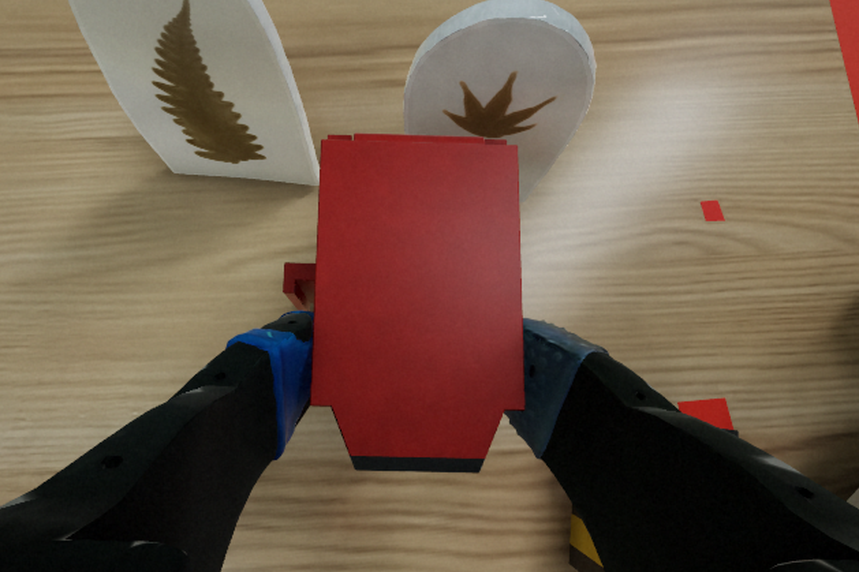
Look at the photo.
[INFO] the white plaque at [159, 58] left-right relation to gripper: Left.
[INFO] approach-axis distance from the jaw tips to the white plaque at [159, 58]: 5.2 centimetres.
